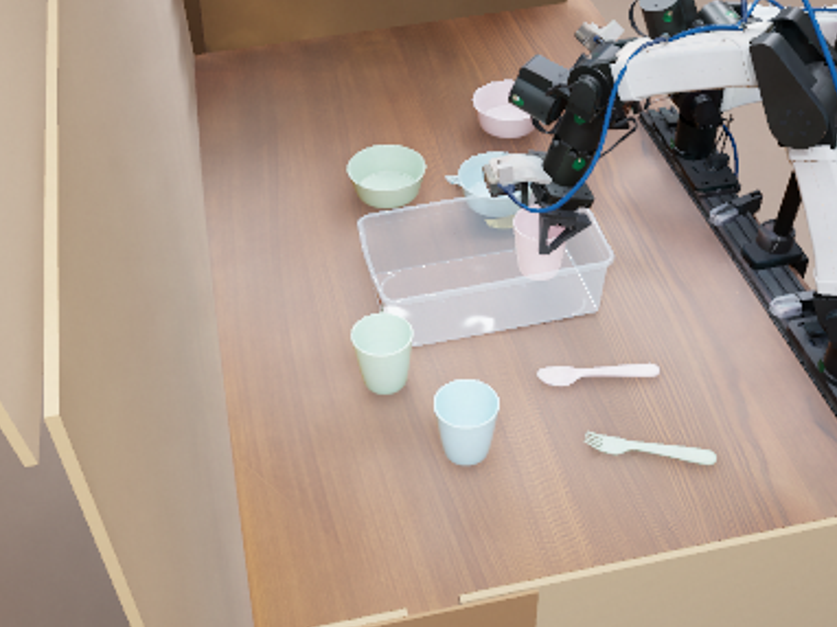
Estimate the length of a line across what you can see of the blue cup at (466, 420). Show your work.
Physical size ≈ 10.1 cm
Edge pixels: (466, 379), (466, 464)
Apparent size = 464 - 379 = 85 px
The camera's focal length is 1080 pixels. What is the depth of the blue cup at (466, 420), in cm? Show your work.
Depth = focal length · physical size / apparent size = 1080 · 10.1 / 85 = 128.3 cm
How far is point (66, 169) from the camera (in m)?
0.436
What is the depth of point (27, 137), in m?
0.419
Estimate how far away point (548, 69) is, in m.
1.327
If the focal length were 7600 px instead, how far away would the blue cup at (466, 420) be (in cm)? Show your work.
Depth = focal length · physical size / apparent size = 7600 · 10.1 / 85 = 903.1 cm
